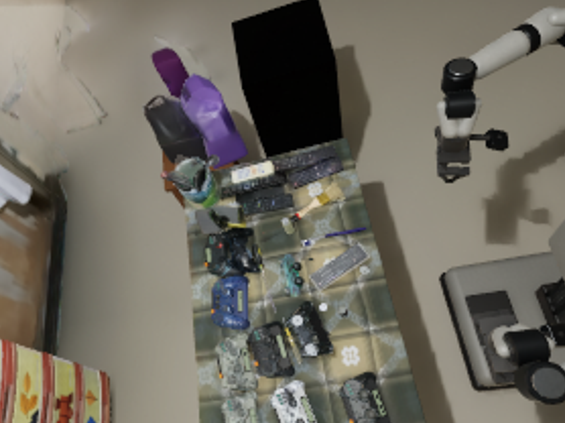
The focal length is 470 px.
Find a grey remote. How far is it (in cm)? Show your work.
Pixel: (350, 255)
Endpoints: (313, 284), (363, 250)
Apparent size = √((363 - 313)² + (284 - 250)²) = 60 px
Actual size ≈ 17.2 cm
Depth = focal length × actual size / apparent size = 470 × 17.2 / 60 = 134.7 cm
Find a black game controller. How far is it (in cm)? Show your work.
Pixel: (269, 350)
Endpoints: (264, 325), (277, 377)
Apparent size = √((277 - 264)² + (377 - 325)²) = 54 px
Actual size ≈ 14.1 cm
Depth = focal length × actual size / apparent size = 470 × 14.1 / 54 = 122.7 cm
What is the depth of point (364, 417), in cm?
114.5
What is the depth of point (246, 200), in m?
1.52
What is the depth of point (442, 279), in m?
2.01
